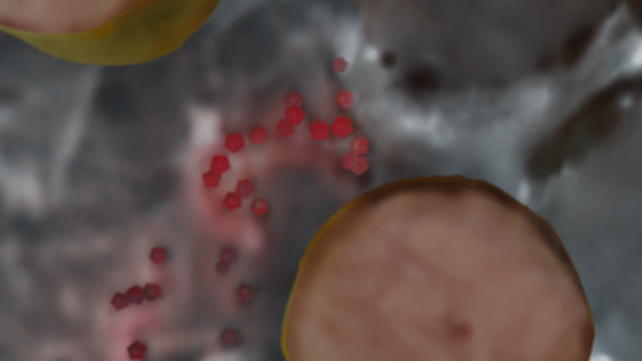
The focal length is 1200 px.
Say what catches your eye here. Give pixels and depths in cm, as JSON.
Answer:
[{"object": "short food cylinder", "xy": [492, 327], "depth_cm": 14.6}]

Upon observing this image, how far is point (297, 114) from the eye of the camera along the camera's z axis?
17.9 centimetres

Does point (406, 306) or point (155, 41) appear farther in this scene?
point (155, 41)

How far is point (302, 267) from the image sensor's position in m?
0.149

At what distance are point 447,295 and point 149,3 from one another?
0.170 ft

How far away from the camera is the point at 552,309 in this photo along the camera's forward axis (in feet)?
0.479

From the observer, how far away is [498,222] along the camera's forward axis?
0.482 feet

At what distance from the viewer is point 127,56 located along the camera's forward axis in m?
0.168

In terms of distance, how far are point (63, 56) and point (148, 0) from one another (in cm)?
2.4

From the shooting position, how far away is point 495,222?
147mm

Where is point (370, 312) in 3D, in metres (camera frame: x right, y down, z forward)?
(0.006, 0.016, 0.147)

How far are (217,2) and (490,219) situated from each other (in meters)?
0.055

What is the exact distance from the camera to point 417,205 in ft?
0.483

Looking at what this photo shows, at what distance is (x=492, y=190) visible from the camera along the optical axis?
0.485 ft

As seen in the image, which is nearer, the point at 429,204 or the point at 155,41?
the point at 429,204

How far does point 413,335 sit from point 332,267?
1.3 cm

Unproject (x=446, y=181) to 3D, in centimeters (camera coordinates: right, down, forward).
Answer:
(1.5, 0.0, 14.8)
